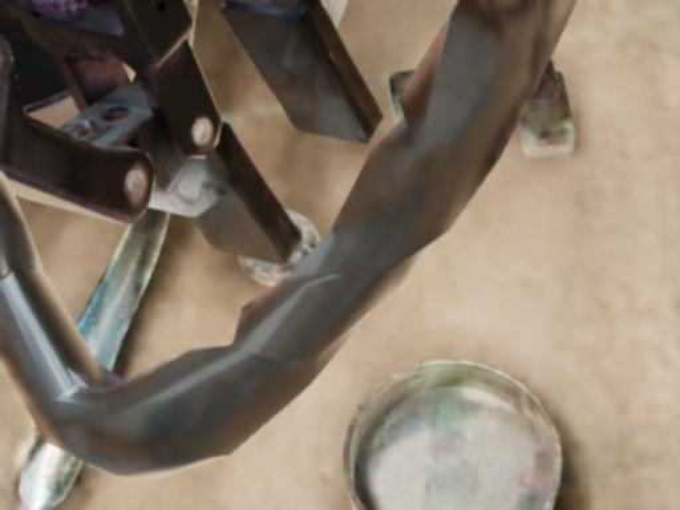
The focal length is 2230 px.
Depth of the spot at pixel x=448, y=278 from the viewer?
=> The camera is 49.0 cm from the spot at pixel x=448, y=278.
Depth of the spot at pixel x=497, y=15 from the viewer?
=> The camera is 18.3 cm from the spot at pixel x=497, y=15.
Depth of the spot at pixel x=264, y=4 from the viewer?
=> The camera is 45.0 cm from the spot at pixel x=264, y=4.
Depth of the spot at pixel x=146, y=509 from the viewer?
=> The camera is 46.6 cm from the spot at pixel x=146, y=509.
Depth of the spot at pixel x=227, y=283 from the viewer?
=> The camera is 49.2 cm from the spot at pixel x=227, y=283.
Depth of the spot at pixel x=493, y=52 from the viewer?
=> The camera is 18.7 cm from the spot at pixel x=493, y=52.
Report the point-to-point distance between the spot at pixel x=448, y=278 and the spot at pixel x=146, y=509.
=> Just about 8.4 cm.
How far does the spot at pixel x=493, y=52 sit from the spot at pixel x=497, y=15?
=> Looks like 0.6 cm.
